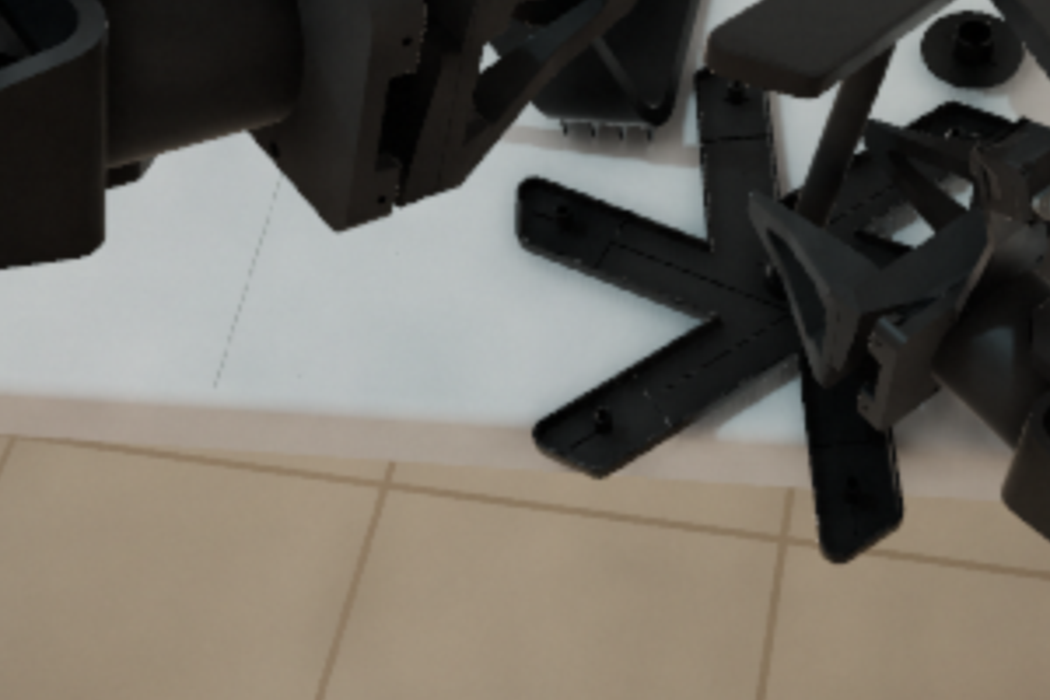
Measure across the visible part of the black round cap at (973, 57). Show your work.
Physical size ≈ 4.0 cm
Endpoints: (973, 10), (973, 91)
Size in pixels = 91 − 10 = 81 px
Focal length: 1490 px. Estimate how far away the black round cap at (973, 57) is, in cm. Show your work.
Distance = focal length × physical size ÷ size in pixels = 1490 × 4.0 ÷ 81 = 73.6 cm
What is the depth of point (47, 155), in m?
0.287
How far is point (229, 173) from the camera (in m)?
0.716
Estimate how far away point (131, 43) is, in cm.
30.0
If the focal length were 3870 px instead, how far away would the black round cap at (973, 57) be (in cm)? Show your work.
Distance = focal length × physical size ÷ size in pixels = 3870 × 4.0 ÷ 81 = 191.1 cm
